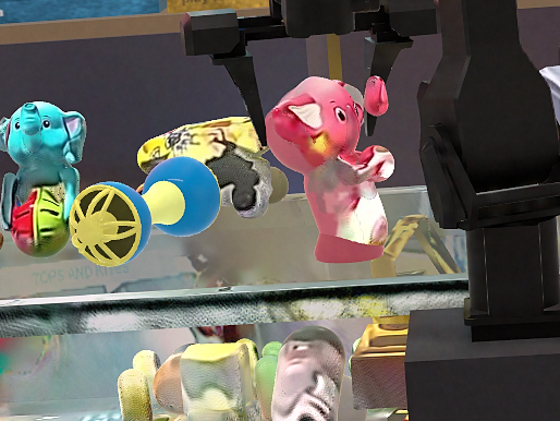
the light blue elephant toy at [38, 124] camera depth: 1.78 metres
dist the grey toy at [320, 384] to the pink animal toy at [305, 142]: 0.23 metres
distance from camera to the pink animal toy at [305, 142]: 1.68 metres
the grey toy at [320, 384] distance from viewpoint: 1.82 metres
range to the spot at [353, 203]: 1.70 metres
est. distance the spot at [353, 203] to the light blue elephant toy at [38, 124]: 0.26 metres
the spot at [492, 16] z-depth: 1.45 metres
